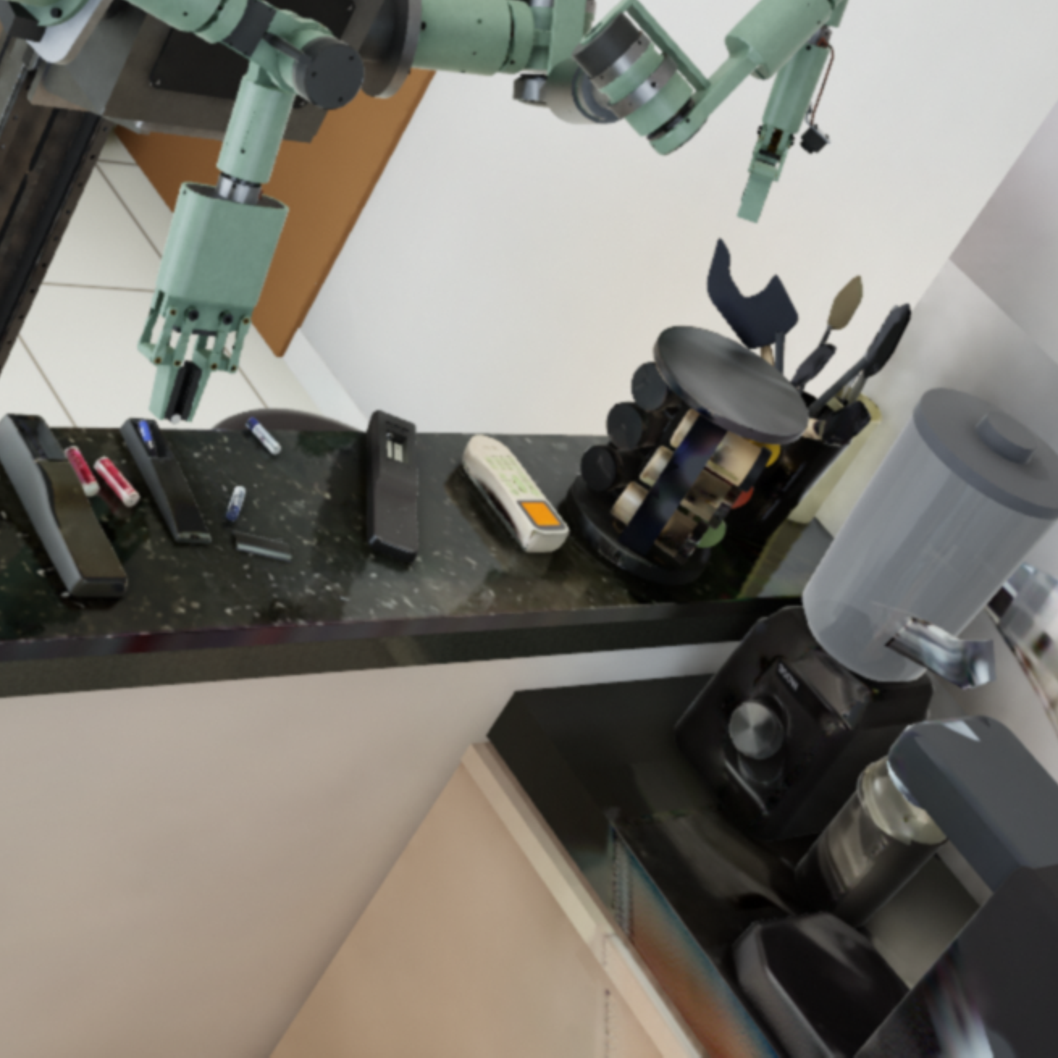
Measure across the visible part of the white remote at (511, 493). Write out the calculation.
Physical size ≈ 14.4 cm
Edges: (471, 439), (554, 550)
Apparent size = √((554 - 471)² + (550 - 439)²) = 139 px
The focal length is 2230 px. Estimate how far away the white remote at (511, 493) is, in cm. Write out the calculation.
Depth = focal length × physical size / apparent size = 2230 × 14.4 / 139 = 231.0 cm
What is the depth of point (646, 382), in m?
2.197
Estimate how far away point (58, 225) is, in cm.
266.5
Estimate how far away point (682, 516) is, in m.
2.215
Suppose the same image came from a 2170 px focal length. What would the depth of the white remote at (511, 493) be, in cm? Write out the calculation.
Depth = focal length × physical size / apparent size = 2170 × 14.4 / 139 = 224.8 cm
